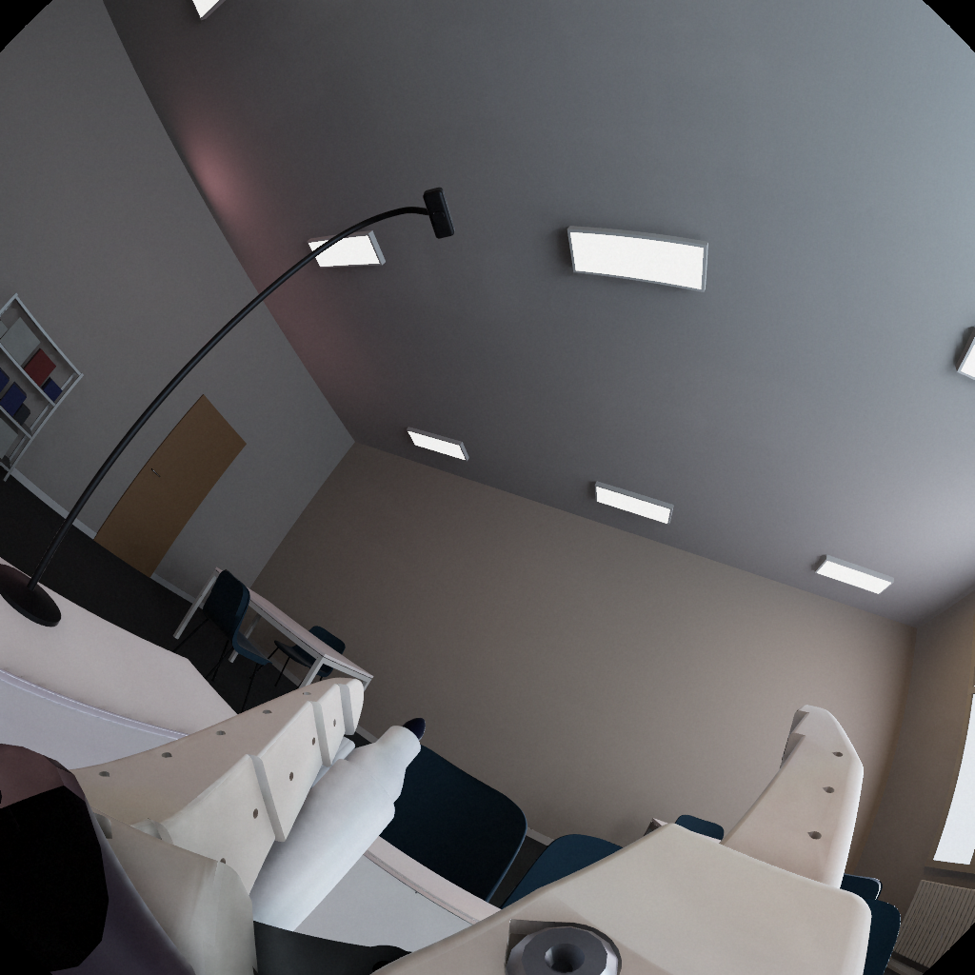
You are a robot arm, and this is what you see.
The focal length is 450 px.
- Should the end effector go left or right so it's aligned with pixel (340,894)?
(A) left
(B) right
- (A)
- Could you tell me how far to the left or right pixel (367,882) is from the fingers?
(A) left 12.3cm
(B) right 12.3cm
- (A)
- gripper has to go left to reach pixel (399,905)?
(A) Yes
(B) No
- (A)
- What is the forward (approach-axis) distance from the jaw tips to pixel (340,894)?
(A) 17.1cm
(B) 31.3cm
(C) 9.3cm
- (A)
- What's the approach distance from the fingertips to pixel (367,882)?
(A) 55.4cm
(B) 34.7cm
(C) 21.7cm
(D) 13.6cm
- (C)
- How far forward of the tool tip is pixel (399,905), along the tool axis?
(A) 38.9cm
(B) 10.1cm
(C) 19.8cm
- (C)
